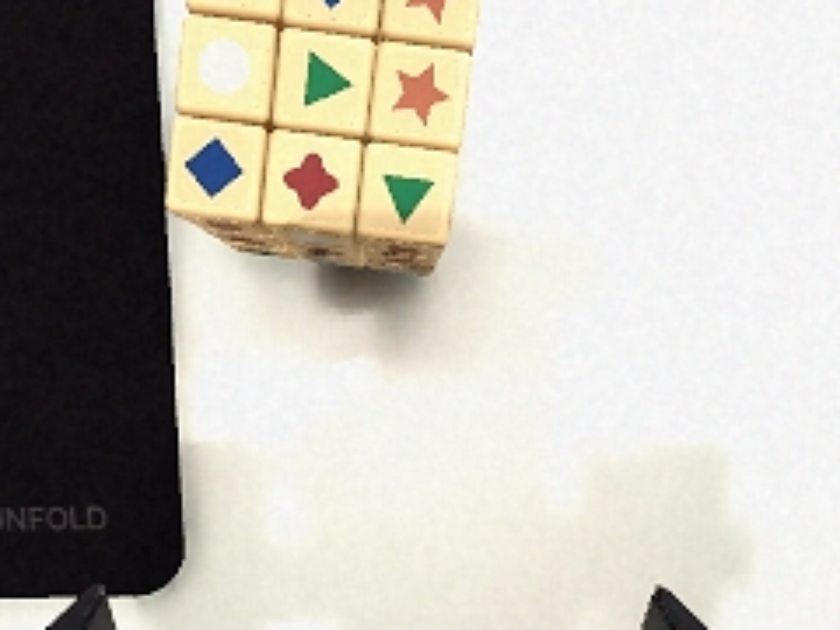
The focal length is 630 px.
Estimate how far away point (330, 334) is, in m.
0.186
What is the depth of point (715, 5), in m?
0.177
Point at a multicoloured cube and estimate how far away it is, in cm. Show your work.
Position in the image: (348, 36)
Edge pixels: (178, 74), (465, 114)
Size in pixels = √((465 − 178)² + (114 − 74)²) = 290 px
Actual size ≈ 5.6 cm
Distance from the camera = focal length × actual size ÷ size in pixels = 630 × 5.6 ÷ 290 = 12.2 cm
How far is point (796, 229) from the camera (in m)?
0.184
